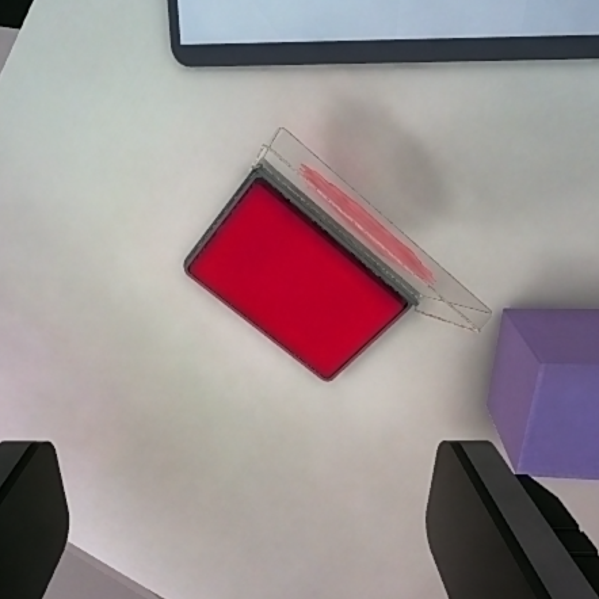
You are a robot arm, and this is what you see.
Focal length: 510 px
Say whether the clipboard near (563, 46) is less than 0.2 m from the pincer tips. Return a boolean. False
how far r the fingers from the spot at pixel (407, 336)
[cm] 25.1 cm
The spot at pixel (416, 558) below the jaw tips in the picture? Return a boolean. True
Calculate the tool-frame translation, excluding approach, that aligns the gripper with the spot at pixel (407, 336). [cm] 9.3 cm right, then 7.5 cm down
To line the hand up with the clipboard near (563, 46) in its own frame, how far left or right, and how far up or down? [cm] 14.2 cm right, then 8.1 cm up
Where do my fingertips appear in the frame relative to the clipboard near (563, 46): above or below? Below
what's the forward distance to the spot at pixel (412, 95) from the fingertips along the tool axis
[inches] 8.6 in
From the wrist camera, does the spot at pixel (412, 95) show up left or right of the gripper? Right
